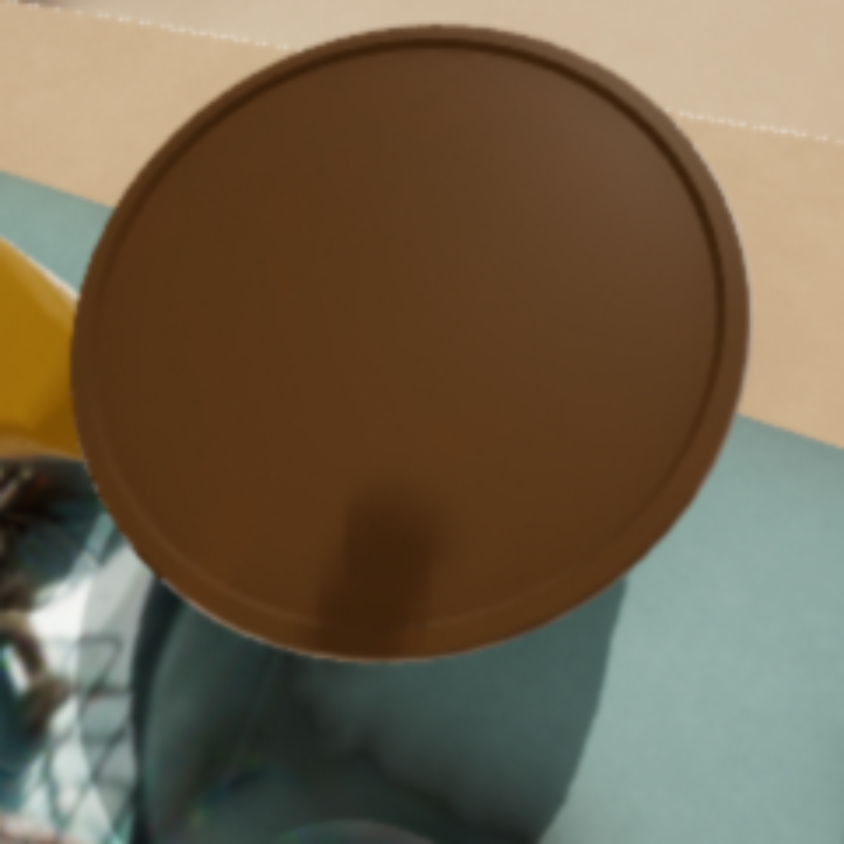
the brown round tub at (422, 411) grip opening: 114 mm.
